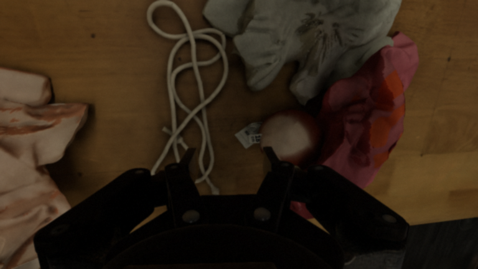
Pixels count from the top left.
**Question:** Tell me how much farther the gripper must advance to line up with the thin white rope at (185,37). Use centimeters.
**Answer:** 9.0

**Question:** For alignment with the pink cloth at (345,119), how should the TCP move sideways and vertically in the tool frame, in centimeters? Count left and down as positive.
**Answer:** (-10.7, -2.9)

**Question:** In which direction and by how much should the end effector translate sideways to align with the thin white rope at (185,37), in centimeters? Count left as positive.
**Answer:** +5.4

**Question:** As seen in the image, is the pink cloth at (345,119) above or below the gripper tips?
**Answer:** above

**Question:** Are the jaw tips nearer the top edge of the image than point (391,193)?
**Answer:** yes

